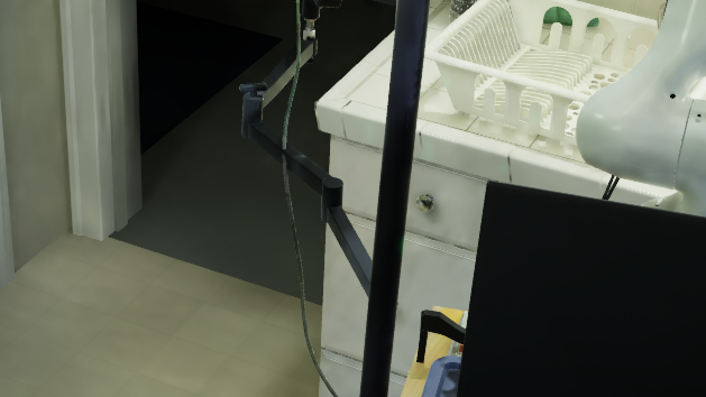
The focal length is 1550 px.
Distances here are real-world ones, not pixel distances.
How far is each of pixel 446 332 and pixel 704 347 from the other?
0.534m

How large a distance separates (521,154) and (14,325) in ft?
5.038

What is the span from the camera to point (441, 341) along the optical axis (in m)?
2.105

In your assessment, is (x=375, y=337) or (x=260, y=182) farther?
(x=260, y=182)

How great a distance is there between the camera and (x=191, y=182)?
13.541 ft

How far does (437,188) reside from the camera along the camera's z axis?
259.6 centimetres

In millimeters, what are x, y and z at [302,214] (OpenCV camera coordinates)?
(-131, 42, 4016)

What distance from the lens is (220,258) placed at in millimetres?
3828

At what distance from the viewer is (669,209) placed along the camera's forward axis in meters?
1.860

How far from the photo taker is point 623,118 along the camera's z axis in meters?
1.794

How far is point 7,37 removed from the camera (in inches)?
135.51

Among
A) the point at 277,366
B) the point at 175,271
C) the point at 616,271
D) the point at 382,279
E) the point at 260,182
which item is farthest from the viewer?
the point at 260,182

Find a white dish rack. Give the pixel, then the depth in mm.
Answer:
(535,86), 2462 mm

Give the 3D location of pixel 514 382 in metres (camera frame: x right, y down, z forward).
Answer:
(0.167, 0.191, 1.602)

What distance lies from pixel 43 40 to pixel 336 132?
47.44 inches

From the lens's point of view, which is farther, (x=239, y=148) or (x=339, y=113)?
(x=239, y=148)

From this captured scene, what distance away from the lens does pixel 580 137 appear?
1.827m

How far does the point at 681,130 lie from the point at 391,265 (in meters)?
0.379
